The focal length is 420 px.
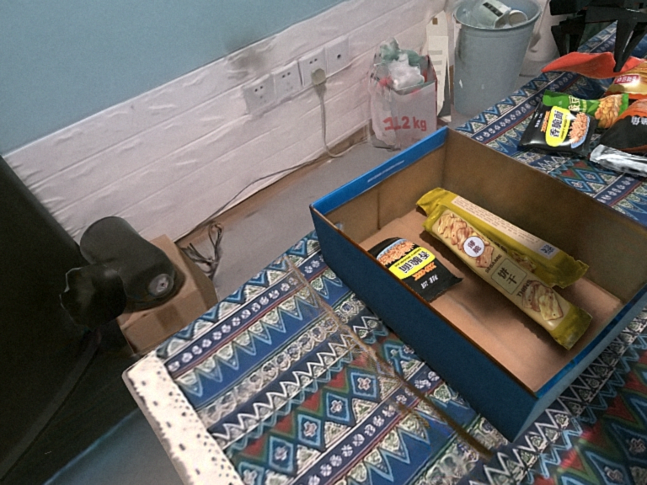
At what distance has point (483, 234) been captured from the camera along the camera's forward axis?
547mm

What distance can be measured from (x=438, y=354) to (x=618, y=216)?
24.0 cm

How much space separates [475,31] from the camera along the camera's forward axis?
1.24m

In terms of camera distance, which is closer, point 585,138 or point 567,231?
point 567,231

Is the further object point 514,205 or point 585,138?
point 585,138

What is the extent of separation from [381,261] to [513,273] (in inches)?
6.15

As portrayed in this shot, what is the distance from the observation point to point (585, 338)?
1.567 feet

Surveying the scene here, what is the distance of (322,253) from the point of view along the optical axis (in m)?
0.58

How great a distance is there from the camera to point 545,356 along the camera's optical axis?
46.9 cm

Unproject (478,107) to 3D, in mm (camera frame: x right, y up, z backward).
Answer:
(522, 456, -1425)

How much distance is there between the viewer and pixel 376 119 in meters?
1.30

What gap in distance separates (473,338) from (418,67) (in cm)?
97.5

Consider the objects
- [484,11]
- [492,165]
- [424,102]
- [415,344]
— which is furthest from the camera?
[484,11]

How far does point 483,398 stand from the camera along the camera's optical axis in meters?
0.41

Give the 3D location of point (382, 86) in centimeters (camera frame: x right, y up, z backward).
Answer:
(16.6, 43.7, -118.2)

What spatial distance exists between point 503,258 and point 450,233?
2.87 inches

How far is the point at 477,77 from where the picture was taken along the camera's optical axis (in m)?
1.35
